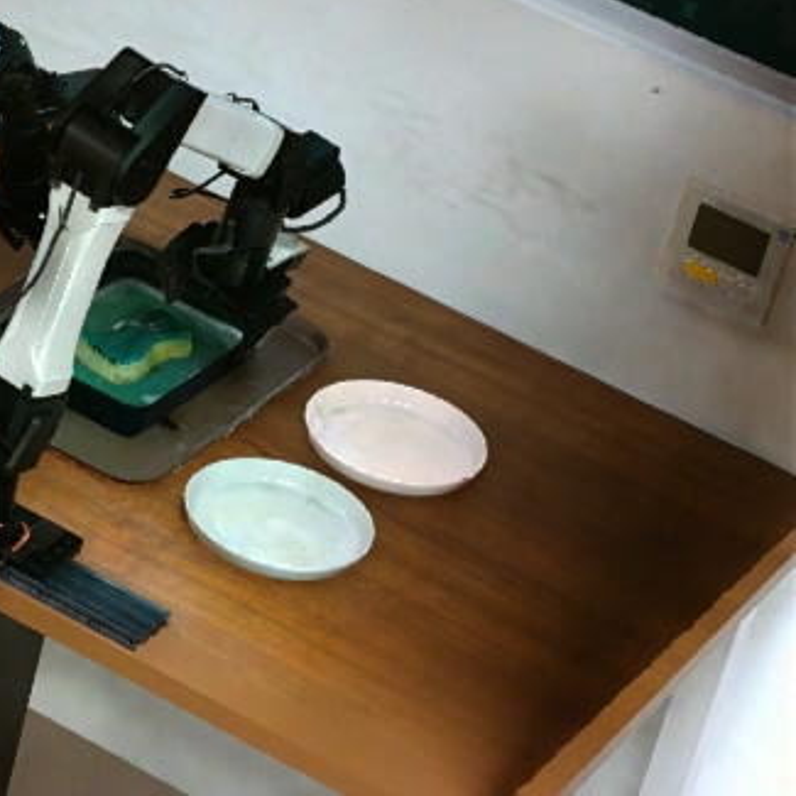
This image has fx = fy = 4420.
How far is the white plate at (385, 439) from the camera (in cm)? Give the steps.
Actual size ~ 18.4 cm
Edges: (306, 409), (482, 467)
Size in pixels = sqrt((482 - 306)**2 + (467 - 409)**2) = 185 px
Depth = focal length * actual size / size in pixels = 4420 * 18.4 / 185 = 439.6 cm
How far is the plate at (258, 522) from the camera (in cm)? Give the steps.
Actual size ~ 18.4 cm
Edges: (184, 496), (371, 543)
Size in pixels = sqrt((371 - 184)**2 + (543 - 496)**2) = 193 px
Depth = focal length * actual size / size in pixels = 4420 * 18.4 / 193 = 421.4 cm
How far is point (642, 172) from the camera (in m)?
4.475
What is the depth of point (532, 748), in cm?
399.6
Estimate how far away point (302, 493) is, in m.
4.280
